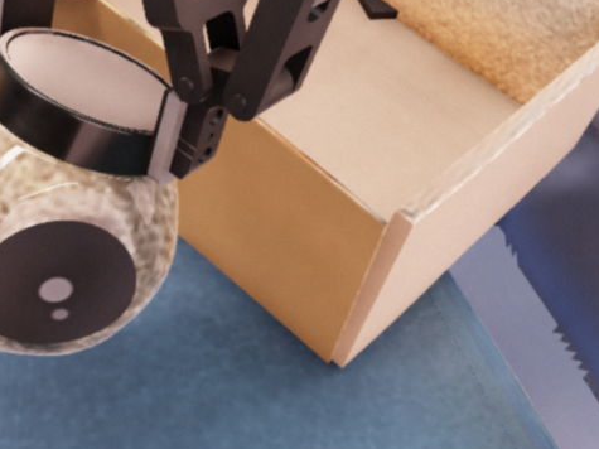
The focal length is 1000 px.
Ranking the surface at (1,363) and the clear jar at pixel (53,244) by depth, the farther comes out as the surface at (1,363).
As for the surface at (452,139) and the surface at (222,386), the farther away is the surface at (452,139).
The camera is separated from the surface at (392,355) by 492 millimetres.
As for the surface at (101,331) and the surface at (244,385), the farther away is the surface at (244,385).
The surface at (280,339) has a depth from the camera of 483 millimetres.
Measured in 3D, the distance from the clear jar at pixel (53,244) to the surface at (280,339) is 183 millimetres.
